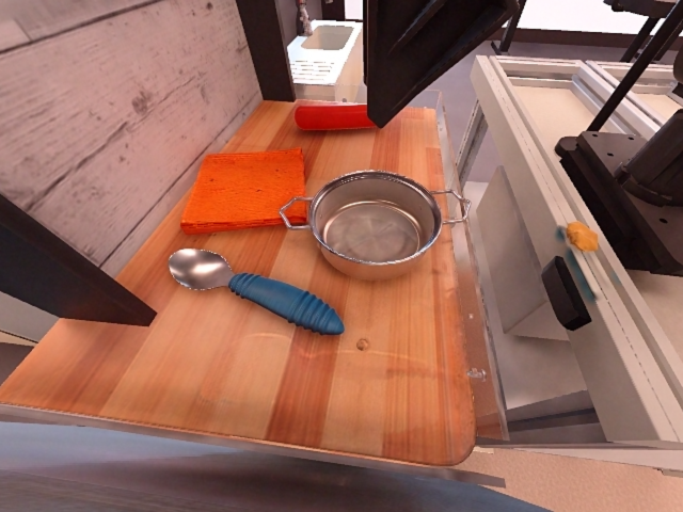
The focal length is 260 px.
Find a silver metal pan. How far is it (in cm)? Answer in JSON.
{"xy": [346, 229], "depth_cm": 21.4}
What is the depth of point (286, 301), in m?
0.157
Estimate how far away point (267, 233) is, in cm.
21.2
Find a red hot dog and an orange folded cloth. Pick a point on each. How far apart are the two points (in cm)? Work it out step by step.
Red hot dog: at (324, 116), depth ≈ 29.5 cm
Orange folded cloth: at (266, 176), depth ≈ 24.1 cm
Difference across the image ≈ 9.8 cm
Depth difference = 29.5 - 24.1 = 5.4 cm
Distance = √(difference across the image² + depth difference²) = √(9.8² + 5.4²) = 11.2 cm
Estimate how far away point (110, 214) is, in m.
0.176
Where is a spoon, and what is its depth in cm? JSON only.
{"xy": [278, 297], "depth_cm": 15.8}
